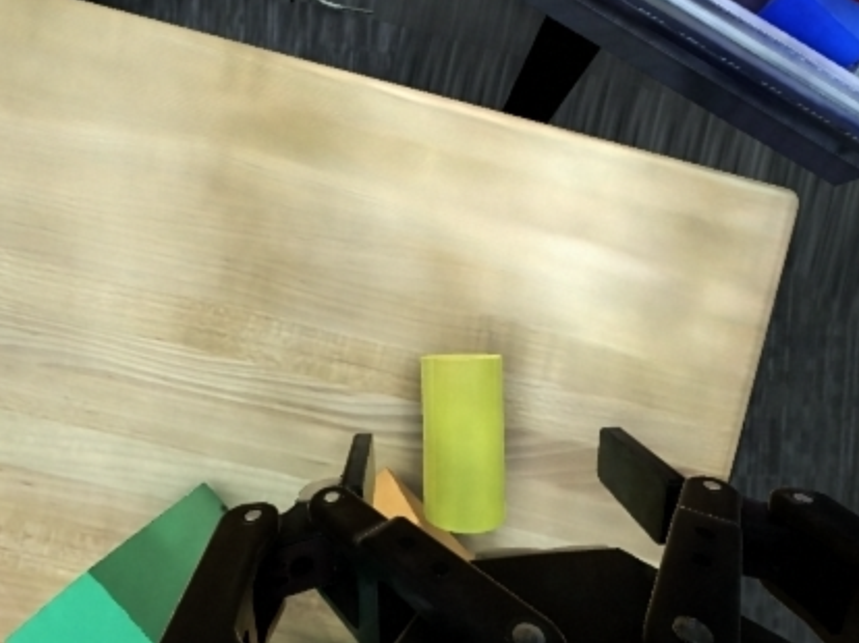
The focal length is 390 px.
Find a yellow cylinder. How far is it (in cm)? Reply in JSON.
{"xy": [459, 397], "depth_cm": 16.7}
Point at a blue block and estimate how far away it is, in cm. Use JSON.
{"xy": [804, 3], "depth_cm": 28.5}
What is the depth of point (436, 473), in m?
0.174
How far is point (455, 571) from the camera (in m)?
0.072
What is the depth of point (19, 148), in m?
0.197
